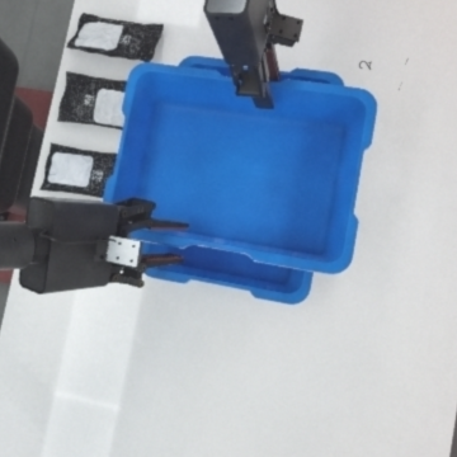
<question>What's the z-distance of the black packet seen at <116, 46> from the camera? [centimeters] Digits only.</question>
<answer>104.5</answer>
